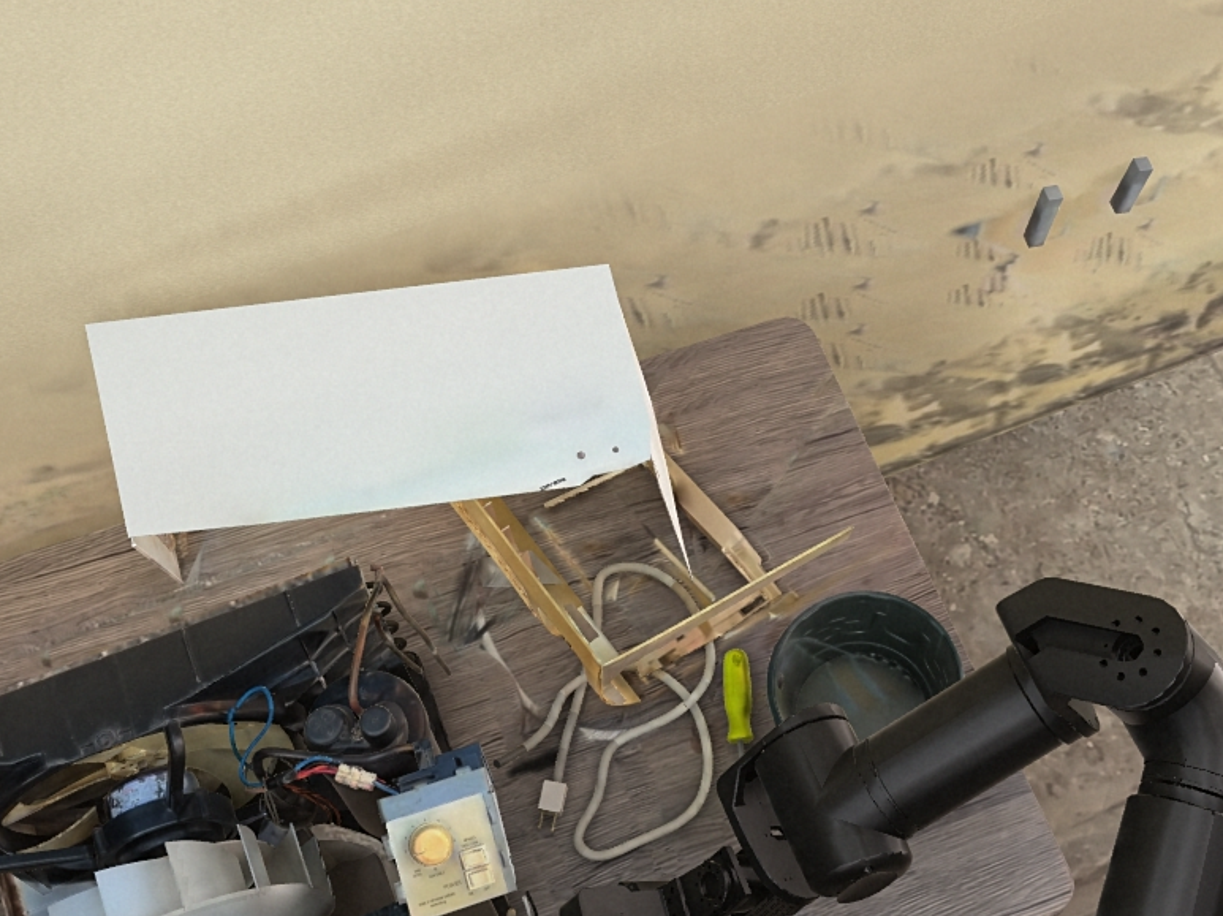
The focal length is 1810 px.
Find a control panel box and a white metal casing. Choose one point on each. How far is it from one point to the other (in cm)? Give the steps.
Control panel box: at (473, 864), depth ≈ 138.5 cm
White metal casing: at (564, 347), depth ≈ 155.4 cm
Offset across the image ≈ 41.2 cm
Depth offset = 155.4 - 138.5 = 16.9 cm
Distance = √(offset across the image² + depth offset²) = √(41.2² + 16.9²) = 44.5 cm
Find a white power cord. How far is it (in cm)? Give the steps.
Pixel: (708, 752)
Edge pixels: (615, 737), (711, 772)
Size in pixels = √((711 - 615)² + (772 - 737)²) = 102 px
Actual size ≈ 9.5 cm
Depth = focal length · actual size / size in pixels = 1810 · 9.5 / 102 = 168.6 cm
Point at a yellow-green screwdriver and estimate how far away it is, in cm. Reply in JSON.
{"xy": [731, 673], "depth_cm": 169.6}
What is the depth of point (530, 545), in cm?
176.5
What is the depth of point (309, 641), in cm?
146.6
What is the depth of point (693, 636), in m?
1.72
